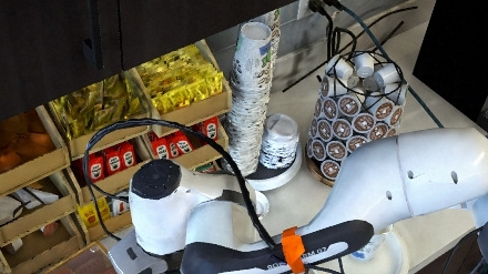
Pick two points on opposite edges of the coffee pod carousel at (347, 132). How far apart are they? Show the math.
True span: about 31.5 cm
Edge pixels: (329, 186), (374, 52)
Apparent span = sqrt((374 - 329)^2 + (186 - 52)^2) = 141 px
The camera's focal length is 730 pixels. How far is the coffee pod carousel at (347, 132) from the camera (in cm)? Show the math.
Distance from the camera = focal length * true span / apparent span = 730 * 31.5 / 141 = 163.1 cm
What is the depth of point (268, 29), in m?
1.419
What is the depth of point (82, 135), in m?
1.322
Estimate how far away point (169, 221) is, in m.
0.997
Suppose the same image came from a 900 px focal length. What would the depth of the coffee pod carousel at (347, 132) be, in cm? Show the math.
Distance from the camera = focal length * true span / apparent span = 900 * 31.5 / 141 = 201.1 cm
